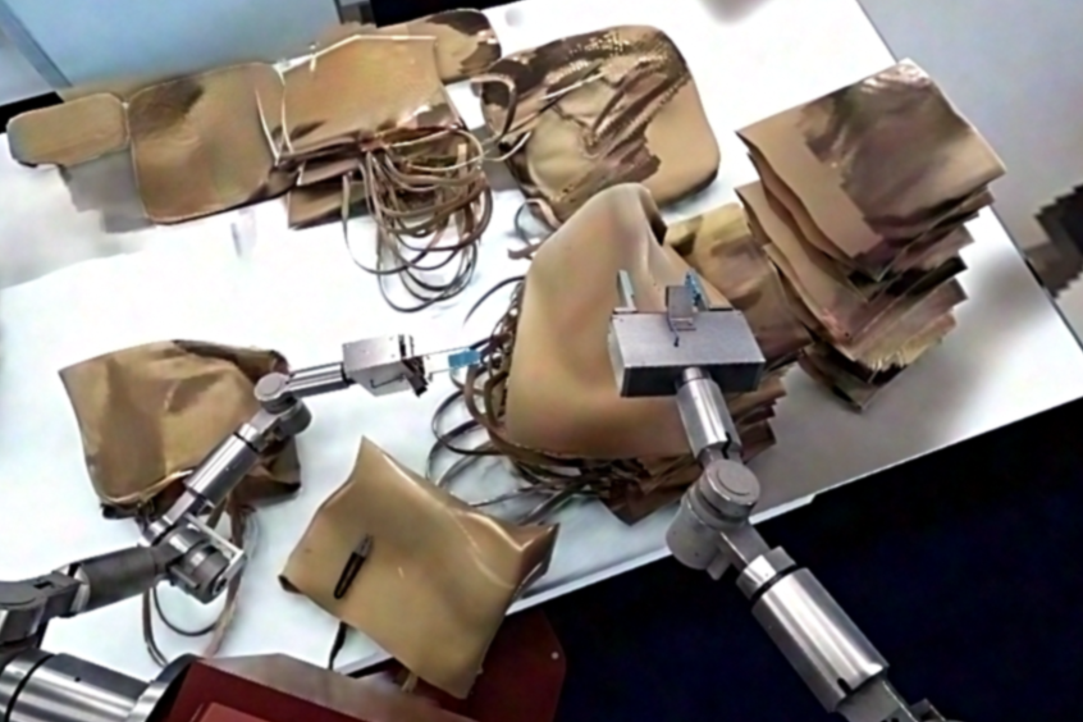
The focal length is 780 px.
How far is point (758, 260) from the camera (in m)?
1.146
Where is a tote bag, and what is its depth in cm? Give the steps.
Pixel: (333, 100)
Endpoints: (283, 112), (437, 73)
Size in pixels = √((437 - 283)² + (112 - 73)²) = 159 px
True size ≈ 31.7 cm
Depth = focal length × true size / size in pixels = 780 × 31.7 / 159 = 155.5 cm
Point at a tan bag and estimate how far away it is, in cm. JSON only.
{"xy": [425, 575], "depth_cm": 120.0}
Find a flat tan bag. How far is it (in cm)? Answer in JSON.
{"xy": [209, 164], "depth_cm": 154.4}
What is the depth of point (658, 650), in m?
1.914
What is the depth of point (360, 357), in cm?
110.5
